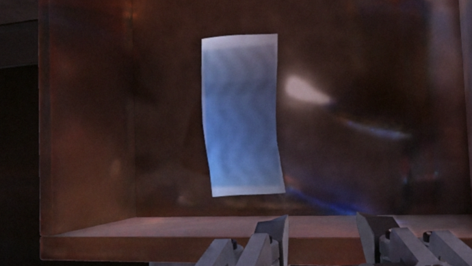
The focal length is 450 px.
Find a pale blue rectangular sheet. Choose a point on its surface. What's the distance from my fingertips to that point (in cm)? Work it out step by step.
Where the fingertips would meet: pixel (322, 219), depth ≈ 23.3 cm
Pale blue rectangular sheet: pixel (253, 155), depth ≈ 41.0 cm
Forward = object depth − fingertip depth = 41.0 − 23.3 = 17.7 cm
Right of the fingertips ≈ -4.8 cm
Down from the fingertips ≈ -2.4 cm
Total distance = √(forward² + right² + down²) = √(17.7² + (-4.8)² + (-2.4)²) = 18.5 cm
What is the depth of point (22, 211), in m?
1.125
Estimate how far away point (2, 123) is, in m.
1.156
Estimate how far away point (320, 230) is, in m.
0.318
